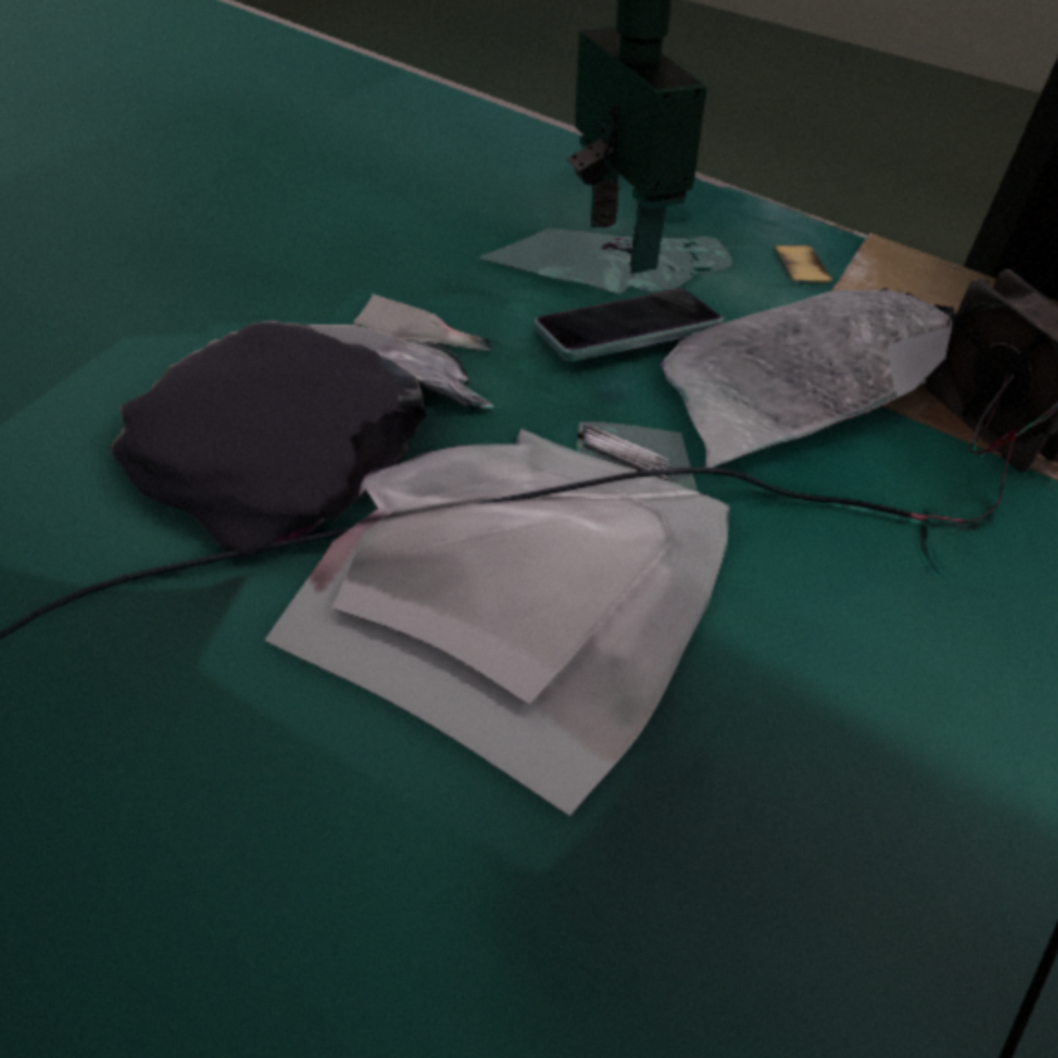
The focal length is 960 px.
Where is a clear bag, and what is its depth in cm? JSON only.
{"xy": [567, 250], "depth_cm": 96.8}
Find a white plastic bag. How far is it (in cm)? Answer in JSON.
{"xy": [446, 574], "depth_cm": 64.1}
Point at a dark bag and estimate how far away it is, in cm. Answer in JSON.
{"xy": [237, 446], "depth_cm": 67.8}
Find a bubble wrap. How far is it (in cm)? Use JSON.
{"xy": [734, 413], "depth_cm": 78.4}
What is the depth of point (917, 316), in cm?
83.4
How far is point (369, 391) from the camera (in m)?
0.736
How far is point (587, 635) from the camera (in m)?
0.617
